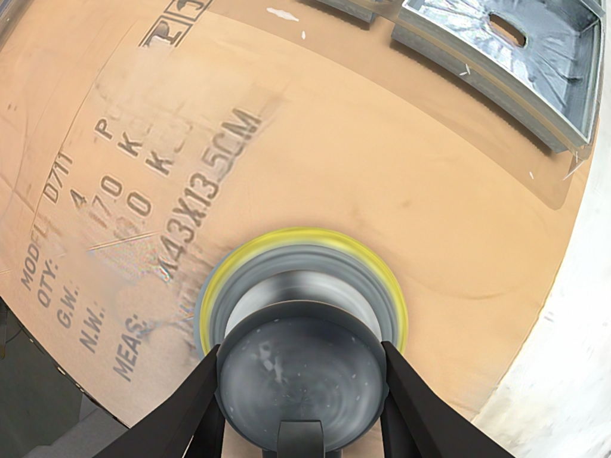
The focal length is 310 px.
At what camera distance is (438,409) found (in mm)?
62

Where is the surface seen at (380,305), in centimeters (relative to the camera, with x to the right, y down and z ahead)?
(3.6, 3.6, 14.0)

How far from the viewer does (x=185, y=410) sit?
66 millimetres

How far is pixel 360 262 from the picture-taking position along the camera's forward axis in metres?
0.150

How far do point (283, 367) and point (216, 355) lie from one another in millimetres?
25

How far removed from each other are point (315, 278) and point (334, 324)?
0.042 meters

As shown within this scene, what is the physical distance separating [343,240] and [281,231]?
0.105ft

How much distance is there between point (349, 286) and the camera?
133 millimetres

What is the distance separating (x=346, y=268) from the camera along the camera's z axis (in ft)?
0.463

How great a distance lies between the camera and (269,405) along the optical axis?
85 mm

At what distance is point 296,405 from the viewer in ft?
0.277

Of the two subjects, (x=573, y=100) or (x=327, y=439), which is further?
(x=573, y=100)

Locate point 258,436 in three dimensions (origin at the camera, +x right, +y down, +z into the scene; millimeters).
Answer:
(-16, 69, 86)

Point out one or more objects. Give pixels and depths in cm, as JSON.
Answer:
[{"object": "box", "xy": [568, 85], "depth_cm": 14.4}, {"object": "grey orbital sander", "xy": [317, 356], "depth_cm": 8.6}]

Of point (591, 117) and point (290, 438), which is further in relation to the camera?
point (591, 117)

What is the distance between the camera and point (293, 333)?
0.289ft

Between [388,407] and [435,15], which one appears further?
[435,15]

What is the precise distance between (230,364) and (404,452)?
65 millimetres
